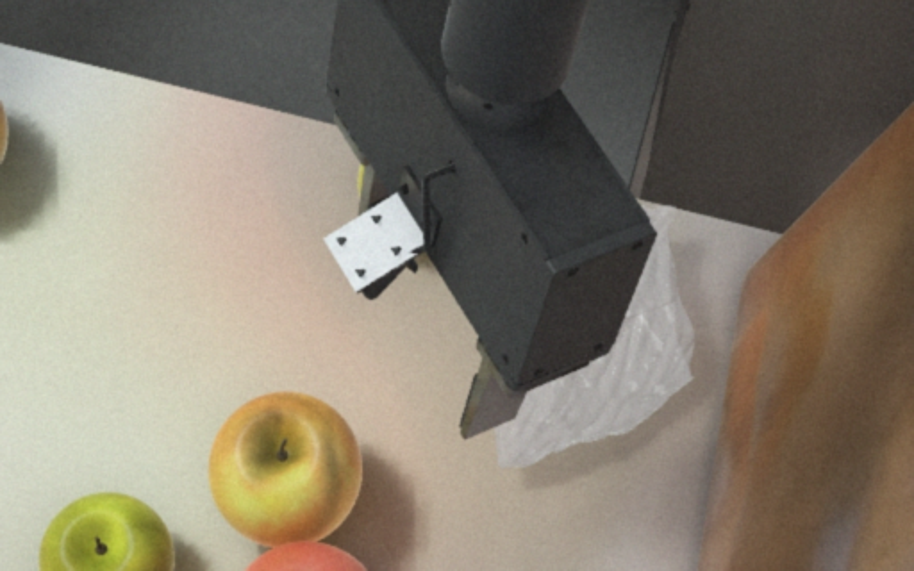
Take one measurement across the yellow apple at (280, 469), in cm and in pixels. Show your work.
Actual size ~ 7.4 cm
Edge pixels: (209, 469), (362, 469)
Apparent size = 362 - 209 = 153 px
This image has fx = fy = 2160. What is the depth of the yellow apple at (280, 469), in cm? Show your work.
Depth = focal length * actual size / apparent size = 2160 * 7.4 / 153 = 104.5 cm
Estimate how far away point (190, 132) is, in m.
1.18
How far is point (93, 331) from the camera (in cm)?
113.3
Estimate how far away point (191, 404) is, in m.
1.12
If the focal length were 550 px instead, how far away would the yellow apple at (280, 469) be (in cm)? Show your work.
Depth = focal length * actual size / apparent size = 550 * 7.4 / 153 = 26.6 cm
